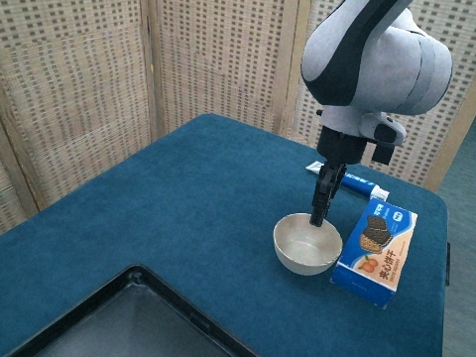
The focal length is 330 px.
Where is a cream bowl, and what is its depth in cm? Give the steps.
Position in the image: (310, 244)
Edge pixels: (273, 244), (341, 244)
Apparent span = 341 - 273 = 68 px
Physical span ~ 11.9 cm
Distance = focal length * physical span / apparent span = 330 * 11.9 / 68 = 57.8 cm
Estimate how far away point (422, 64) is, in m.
0.359
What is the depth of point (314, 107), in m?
0.974
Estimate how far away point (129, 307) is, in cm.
47.5
